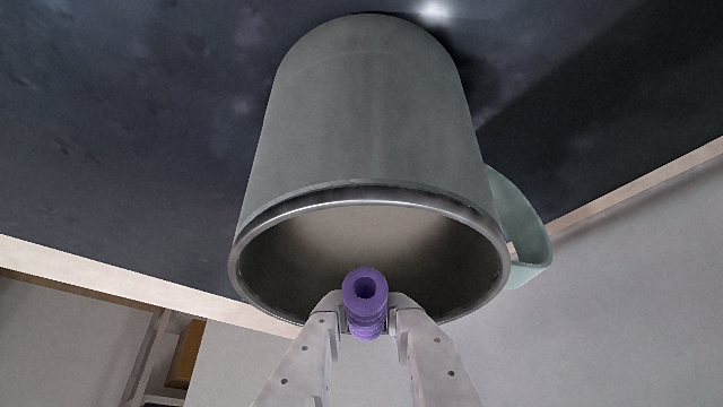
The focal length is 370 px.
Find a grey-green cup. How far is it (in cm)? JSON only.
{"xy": [380, 184], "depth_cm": 8.7}
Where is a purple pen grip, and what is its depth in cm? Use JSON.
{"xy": [371, 292], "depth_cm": 11.0}
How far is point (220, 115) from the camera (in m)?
0.181
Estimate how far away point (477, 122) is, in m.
0.184
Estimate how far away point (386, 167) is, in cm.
8.9
